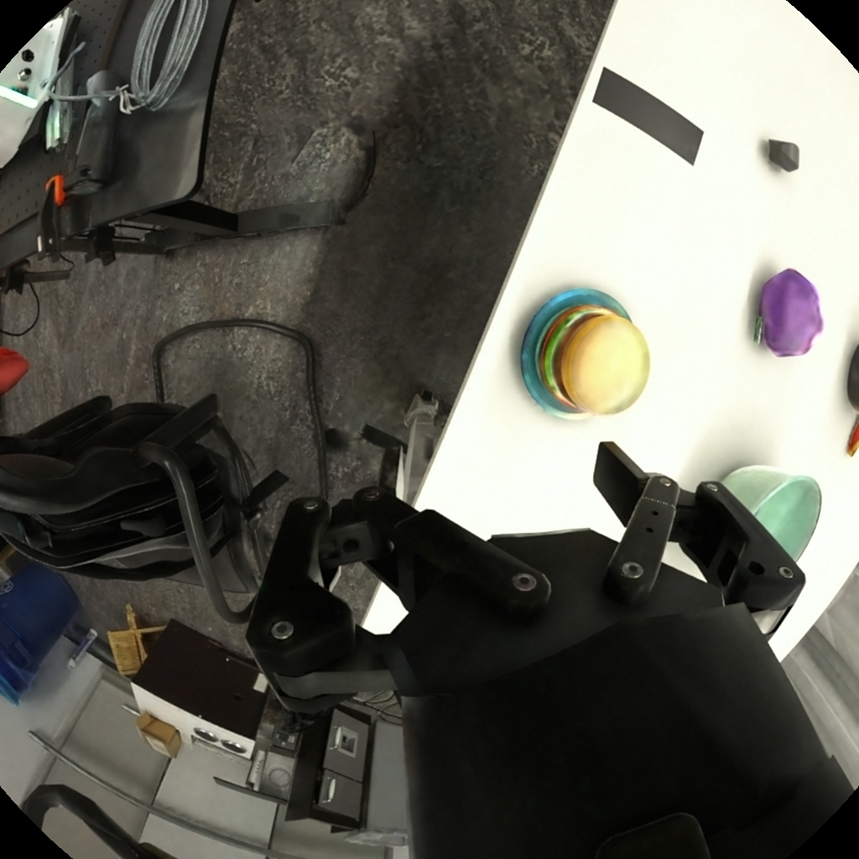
How much further along its pointing direction must the tool tip go to reach the level of the purple toy seen at <789, 317>, in meters?
0.082

What is the distance that the fingertips are from the grey toy seen at <773, 161>, in meters?
0.414

In the approach direction, what's the distance between the fingertips and the point at <445, 474>, in meters?
0.122

Determine the axial distance between the fingertips and the point at <209, 68>. Use meters.
0.177

Which ways, and how much each, should the gripper shift so its fingertips land on the point at <613, 178>, in meters? Count right and up and forward as positive.
(0.113, 0.170, 0.131)

how to center the jaws on the purple toy seen at <789, 317>? left or right, up or down, how much
Use meters. Use signs: + is right and up.
(0.283, 0.083)

Left or right: where is the point at <209, 68> relative to the jaws?
left

Give the lateral move that would center the gripper on the point at <445, 474>. Use meters. Count right as positive.
-0.018

